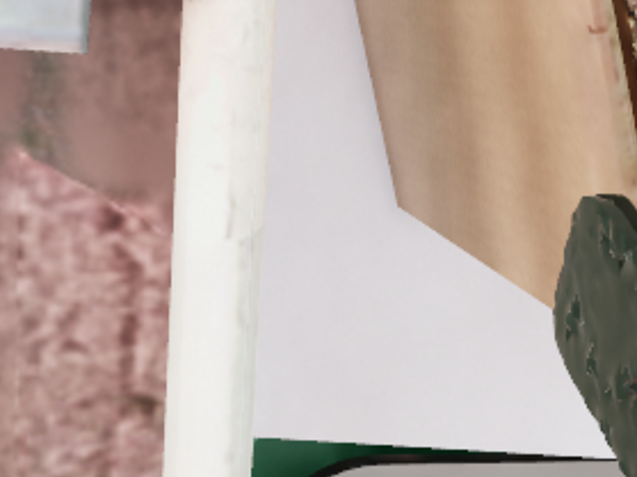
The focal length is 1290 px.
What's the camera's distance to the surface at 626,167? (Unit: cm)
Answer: 38.4 cm.
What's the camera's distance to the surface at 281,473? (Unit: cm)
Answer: 129.8 cm.
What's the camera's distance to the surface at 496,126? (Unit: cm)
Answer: 48.7 cm.
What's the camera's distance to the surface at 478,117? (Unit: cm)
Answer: 50.6 cm.
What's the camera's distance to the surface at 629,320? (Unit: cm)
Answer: 14.7 cm.
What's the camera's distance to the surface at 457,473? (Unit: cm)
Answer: 125.9 cm.
